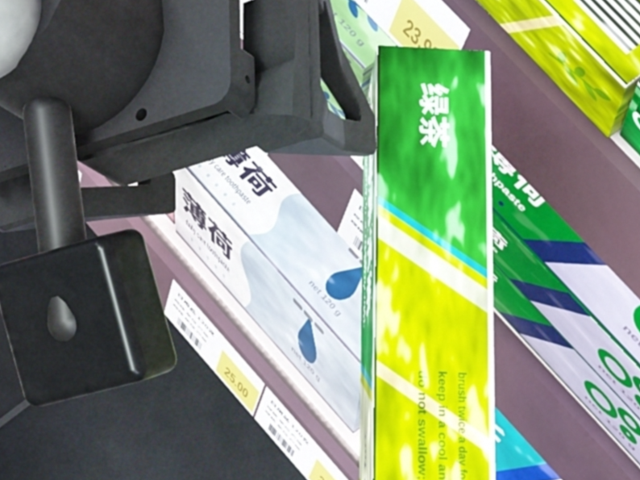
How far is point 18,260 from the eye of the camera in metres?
0.641

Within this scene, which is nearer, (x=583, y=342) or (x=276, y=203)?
(x=583, y=342)

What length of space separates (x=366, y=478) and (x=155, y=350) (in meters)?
0.126

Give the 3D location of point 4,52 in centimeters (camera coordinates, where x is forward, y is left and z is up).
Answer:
(62.1, 8.6, 5.1)

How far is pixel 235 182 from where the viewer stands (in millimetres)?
1294

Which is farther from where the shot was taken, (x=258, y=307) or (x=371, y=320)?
(x=258, y=307)

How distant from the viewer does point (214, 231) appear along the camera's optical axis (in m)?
1.328

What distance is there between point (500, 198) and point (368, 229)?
28.9 centimetres

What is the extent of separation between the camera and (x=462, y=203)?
75.6cm

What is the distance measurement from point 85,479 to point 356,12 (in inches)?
21.98

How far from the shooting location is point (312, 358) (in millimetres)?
1325

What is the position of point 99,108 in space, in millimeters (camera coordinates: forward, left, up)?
(658, 64, 38)

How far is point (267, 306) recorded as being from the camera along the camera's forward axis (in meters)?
1.336

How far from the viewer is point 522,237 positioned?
1048 millimetres

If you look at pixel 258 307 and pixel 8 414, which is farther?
pixel 8 414

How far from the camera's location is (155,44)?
26.02 inches

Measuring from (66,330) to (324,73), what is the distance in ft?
0.448
